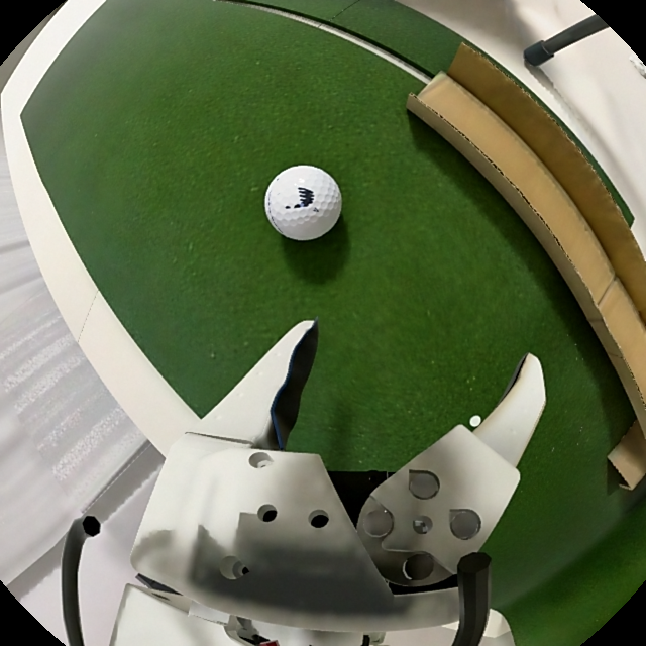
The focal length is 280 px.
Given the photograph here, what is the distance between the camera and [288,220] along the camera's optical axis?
0.14m

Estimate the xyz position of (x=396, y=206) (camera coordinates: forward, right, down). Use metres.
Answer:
(0.163, 0.045, -0.072)

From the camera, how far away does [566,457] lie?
16.2 cm

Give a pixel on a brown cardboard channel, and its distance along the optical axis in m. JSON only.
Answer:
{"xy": [540, 173], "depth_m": 0.139}

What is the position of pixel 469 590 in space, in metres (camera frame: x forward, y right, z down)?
(0.015, 0.014, 0.025)

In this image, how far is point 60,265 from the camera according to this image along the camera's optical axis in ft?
0.74

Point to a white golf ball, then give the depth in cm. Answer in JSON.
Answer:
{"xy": [300, 195], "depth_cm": 12.9}

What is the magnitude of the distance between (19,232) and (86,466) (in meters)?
0.79

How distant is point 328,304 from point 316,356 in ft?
0.11

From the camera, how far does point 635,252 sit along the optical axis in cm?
10.8

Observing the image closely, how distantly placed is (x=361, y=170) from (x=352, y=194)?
0.02 meters

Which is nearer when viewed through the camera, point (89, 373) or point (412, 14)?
point (412, 14)

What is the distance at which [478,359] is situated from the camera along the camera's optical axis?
0.546ft

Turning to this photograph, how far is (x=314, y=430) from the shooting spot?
19.0 cm

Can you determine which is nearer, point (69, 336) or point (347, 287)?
point (347, 287)

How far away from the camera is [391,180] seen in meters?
0.16

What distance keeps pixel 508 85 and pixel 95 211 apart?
1.170ft

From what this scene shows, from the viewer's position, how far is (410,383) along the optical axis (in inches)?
6.91
